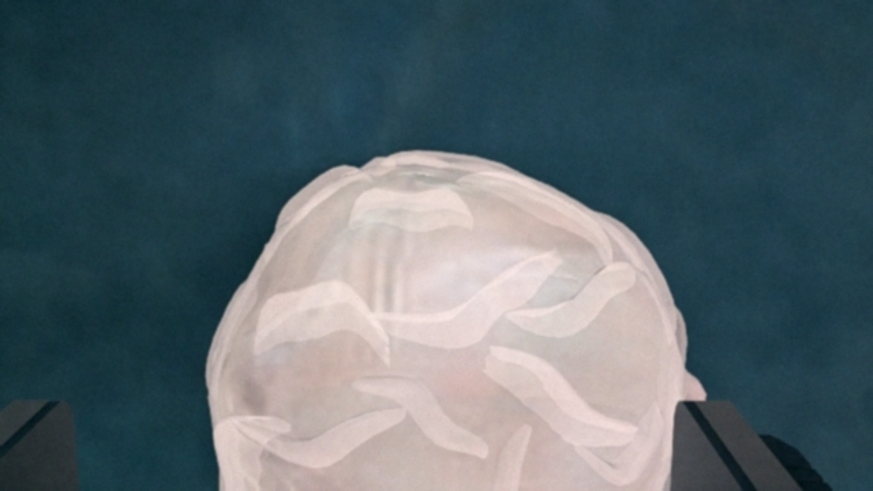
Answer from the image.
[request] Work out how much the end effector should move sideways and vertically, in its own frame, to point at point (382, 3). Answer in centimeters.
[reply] left: 0.7 cm, then up: 7.0 cm
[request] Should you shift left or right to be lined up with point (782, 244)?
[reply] right
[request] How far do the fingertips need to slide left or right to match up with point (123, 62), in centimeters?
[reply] left: 8.2 cm
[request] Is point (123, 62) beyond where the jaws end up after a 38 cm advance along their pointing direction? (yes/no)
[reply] no
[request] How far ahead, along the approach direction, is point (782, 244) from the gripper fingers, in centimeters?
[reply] 16.0 cm
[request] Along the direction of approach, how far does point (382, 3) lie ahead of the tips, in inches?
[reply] 6.3 in
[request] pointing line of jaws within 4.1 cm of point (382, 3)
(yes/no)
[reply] no
